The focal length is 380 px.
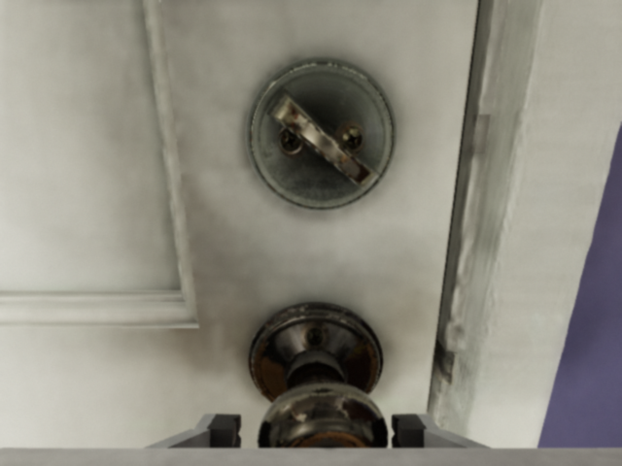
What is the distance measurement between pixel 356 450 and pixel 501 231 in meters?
0.102

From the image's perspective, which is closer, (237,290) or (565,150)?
(565,150)

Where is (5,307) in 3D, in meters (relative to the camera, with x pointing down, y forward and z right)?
(0.039, 0.197, -0.160)

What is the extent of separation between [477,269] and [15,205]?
0.227 metres

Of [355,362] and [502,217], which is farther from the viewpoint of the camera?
[355,362]

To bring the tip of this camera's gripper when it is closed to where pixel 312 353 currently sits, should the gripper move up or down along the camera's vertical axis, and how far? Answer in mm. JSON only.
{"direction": "up", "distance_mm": 25}

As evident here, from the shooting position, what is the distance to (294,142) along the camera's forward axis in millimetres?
151

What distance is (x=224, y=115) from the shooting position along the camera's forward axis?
6.19 inches

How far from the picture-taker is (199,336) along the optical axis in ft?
0.635

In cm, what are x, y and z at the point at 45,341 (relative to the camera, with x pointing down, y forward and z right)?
(5.6, 19.5, -13.8)

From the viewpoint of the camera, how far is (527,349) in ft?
0.562

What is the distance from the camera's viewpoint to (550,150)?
0.142 m

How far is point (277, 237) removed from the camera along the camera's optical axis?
6.90 inches

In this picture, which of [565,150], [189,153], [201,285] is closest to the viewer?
[565,150]

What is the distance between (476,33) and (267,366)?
0.581 feet

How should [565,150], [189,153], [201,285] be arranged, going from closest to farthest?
1. [565,150]
2. [189,153]
3. [201,285]

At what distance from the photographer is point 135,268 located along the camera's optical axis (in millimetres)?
200

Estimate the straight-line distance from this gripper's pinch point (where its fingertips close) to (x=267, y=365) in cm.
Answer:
4.3

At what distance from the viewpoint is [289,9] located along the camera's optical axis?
14.4cm

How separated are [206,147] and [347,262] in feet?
0.271

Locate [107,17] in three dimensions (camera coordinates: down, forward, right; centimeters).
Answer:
(-9.2, 16.1, -8.7)

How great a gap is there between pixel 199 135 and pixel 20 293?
139mm

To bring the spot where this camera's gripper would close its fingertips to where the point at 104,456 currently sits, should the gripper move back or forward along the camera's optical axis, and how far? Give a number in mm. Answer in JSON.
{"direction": "back", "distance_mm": 56}

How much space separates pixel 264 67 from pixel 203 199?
6.2 cm

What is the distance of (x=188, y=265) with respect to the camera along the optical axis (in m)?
0.184

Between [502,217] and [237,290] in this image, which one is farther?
[237,290]

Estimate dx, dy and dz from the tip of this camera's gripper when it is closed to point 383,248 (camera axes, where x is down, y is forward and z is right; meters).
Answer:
(-0.075, 0.021, 0.032)
